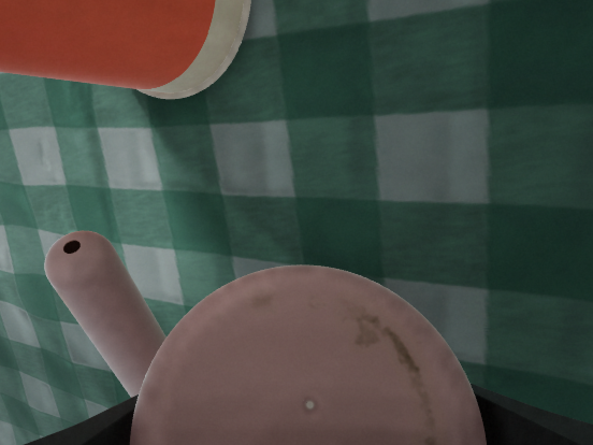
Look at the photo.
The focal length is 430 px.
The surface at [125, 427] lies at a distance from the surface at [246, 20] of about 6 in.
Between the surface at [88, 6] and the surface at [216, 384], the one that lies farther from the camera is the surface at [88, 6].
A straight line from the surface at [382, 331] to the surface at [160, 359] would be 2 in long.
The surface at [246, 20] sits 6 in from the camera.
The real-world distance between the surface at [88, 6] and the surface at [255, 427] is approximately 4 in.
